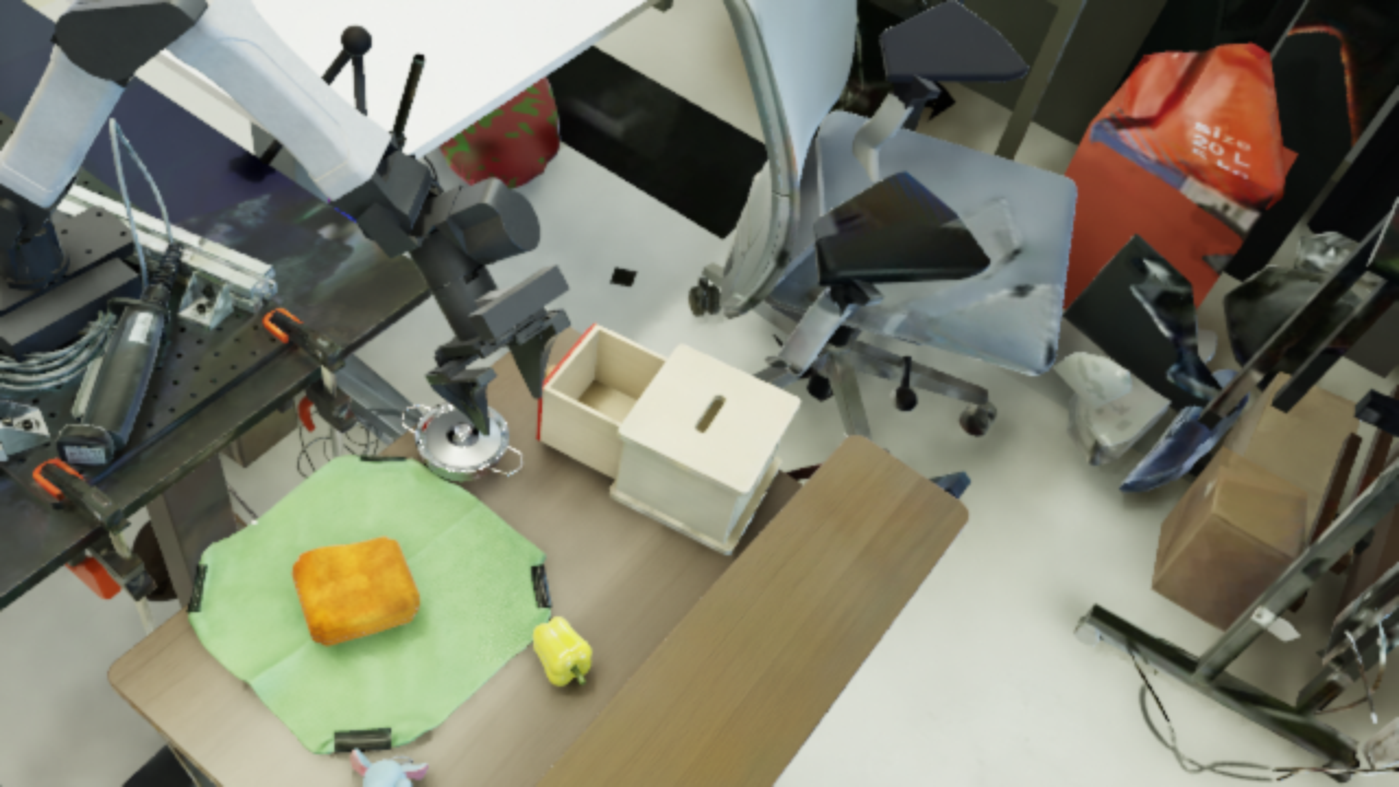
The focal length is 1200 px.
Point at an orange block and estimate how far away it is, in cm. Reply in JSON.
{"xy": [359, 608], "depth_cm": 111.5}
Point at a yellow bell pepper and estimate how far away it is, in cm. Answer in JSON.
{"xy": [560, 665], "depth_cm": 112.3}
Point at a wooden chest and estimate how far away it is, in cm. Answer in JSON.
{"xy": [698, 477], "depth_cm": 122.0}
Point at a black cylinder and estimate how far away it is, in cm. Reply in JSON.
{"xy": [95, 416], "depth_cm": 111.5}
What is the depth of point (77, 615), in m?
1.849
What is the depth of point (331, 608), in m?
1.109
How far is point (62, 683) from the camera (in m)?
1.780
